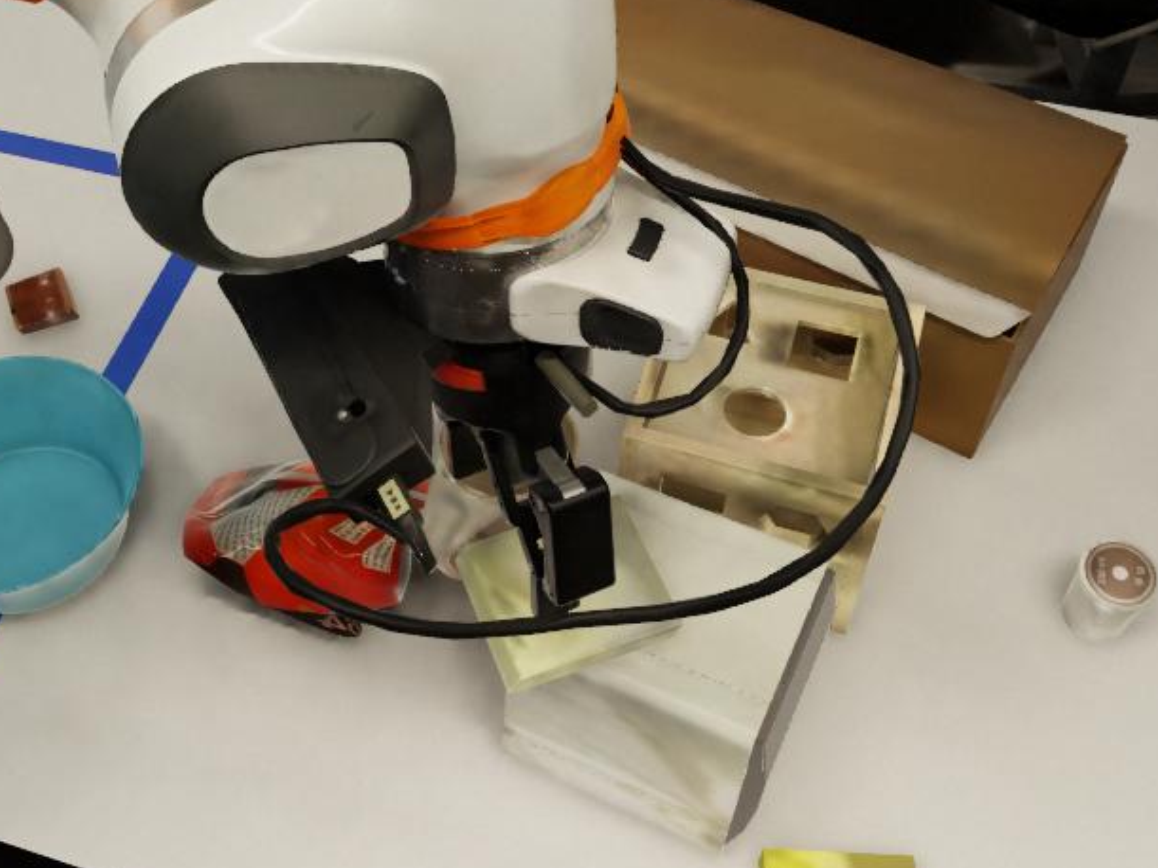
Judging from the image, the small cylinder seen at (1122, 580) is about 6.1 cm long.
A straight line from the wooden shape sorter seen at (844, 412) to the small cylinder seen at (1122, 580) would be 18.8 cm long.
